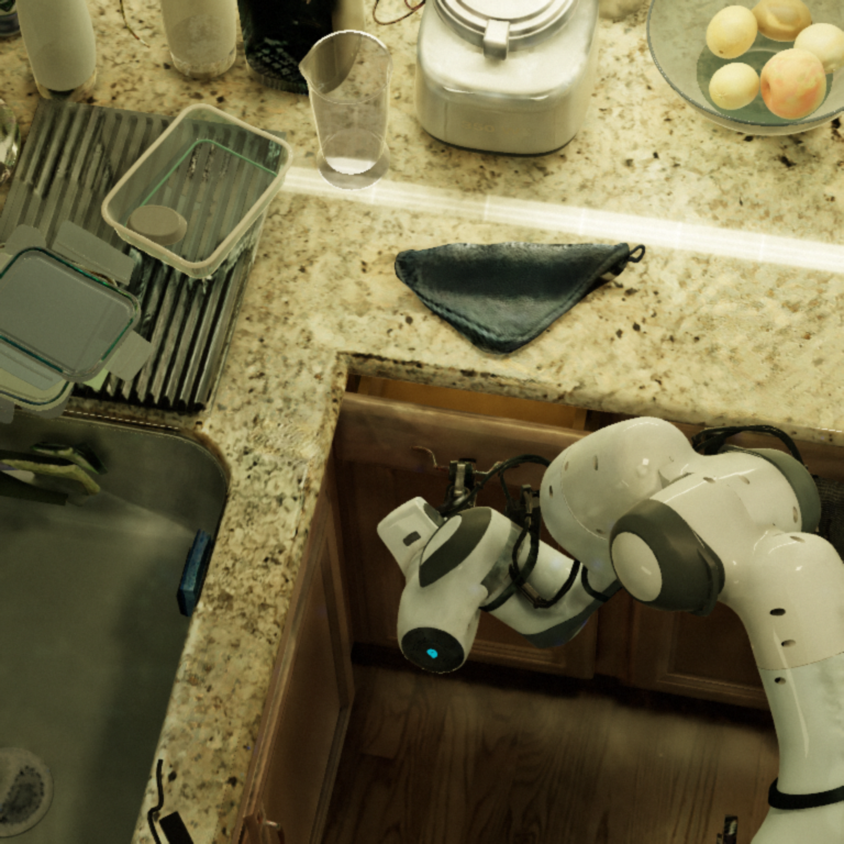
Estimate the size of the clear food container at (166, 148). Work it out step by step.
Actual size ≈ 20.2 cm
Edge pixels: (146, 251), (249, 124)
Size in pixels = √((249 - 146)² + (251 - 124)²) = 164 px
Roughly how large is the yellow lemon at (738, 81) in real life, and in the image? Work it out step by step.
Actual size ≈ 6.1 cm
Edge pixels: (716, 104), (752, 68)
Size in pixels = √((752 - 716)² + (104 - 68)²) = 51 px
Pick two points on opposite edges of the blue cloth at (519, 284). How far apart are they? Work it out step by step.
Actual size ≈ 12.8 cm
Edge pixels: (519, 241), (519, 348)
Size in pixels = 348 - 241 = 107 px
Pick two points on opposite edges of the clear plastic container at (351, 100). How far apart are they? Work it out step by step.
Actual size ≈ 9.0 cm
Edge pixels: (312, 110), (388, 110)
Size in pixels = 388 - 312 = 76 px
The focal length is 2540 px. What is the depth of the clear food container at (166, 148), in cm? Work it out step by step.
Depth = focal length · actual size / size in pixels = 2540 · 20.2 / 164 = 312.9 cm
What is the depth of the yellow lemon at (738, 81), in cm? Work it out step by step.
Depth = focal length · actual size / size in pixels = 2540 · 6.1 / 51 = 303.8 cm
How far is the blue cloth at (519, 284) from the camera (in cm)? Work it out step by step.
Depth = focal length · actual size / size in pixels = 2540 · 12.8 / 107 = 303.9 cm
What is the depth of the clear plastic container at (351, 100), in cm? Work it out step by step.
Depth = focal length · actual size / size in pixels = 2540 · 9.0 / 76 = 300.8 cm
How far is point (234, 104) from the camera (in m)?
3.12
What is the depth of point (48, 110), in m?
3.10
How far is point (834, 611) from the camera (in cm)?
227.3
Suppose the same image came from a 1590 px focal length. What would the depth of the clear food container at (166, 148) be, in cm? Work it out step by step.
Depth = focal length · actual size / size in pixels = 1590 · 20.2 / 164 = 195.8 cm
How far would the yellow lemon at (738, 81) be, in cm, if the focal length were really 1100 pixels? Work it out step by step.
Depth = focal length · actual size / size in pixels = 1100 · 6.1 / 51 = 131.6 cm
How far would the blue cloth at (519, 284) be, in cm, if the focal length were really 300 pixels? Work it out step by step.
Depth = focal length · actual size / size in pixels = 300 · 12.8 / 107 = 35.9 cm
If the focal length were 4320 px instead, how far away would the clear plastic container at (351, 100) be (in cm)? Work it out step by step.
Depth = focal length · actual size / size in pixels = 4320 · 9.0 / 76 = 511.6 cm
